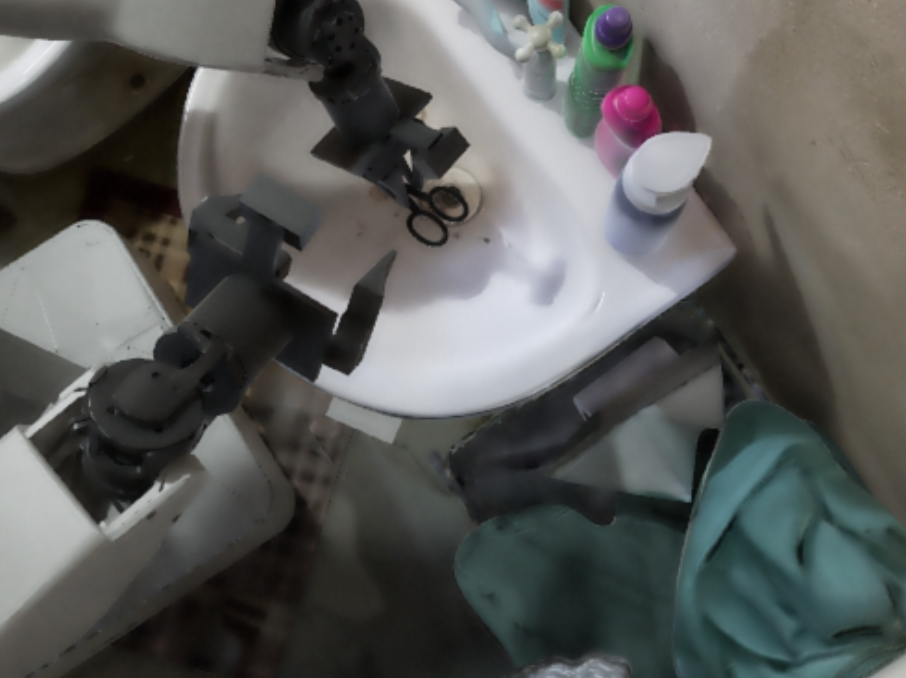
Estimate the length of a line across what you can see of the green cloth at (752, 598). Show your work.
Real size: about 23.1 cm
Edges: (676, 673), (865, 490)
Size in the image = sqrt((865 - 676)^2 + (673 - 490)^2) = 263 px
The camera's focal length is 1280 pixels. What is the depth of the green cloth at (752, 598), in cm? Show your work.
Distance from the camera = focal length * real size / size in the image = 1280 * 23.1 / 263 = 112.4 cm
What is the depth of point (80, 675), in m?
1.907
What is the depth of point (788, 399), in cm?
125.7
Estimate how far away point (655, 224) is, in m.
1.012
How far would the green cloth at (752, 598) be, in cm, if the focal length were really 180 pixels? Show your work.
Distance from the camera = focal length * real size / size in the image = 180 * 23.1 / 263 = 15.8 cm
